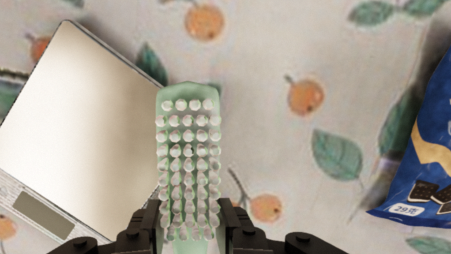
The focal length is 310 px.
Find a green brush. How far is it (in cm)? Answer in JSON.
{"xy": [192, 160], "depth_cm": 15.0}
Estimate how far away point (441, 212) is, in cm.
19.7
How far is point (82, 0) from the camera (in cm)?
18.4
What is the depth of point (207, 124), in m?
0.146
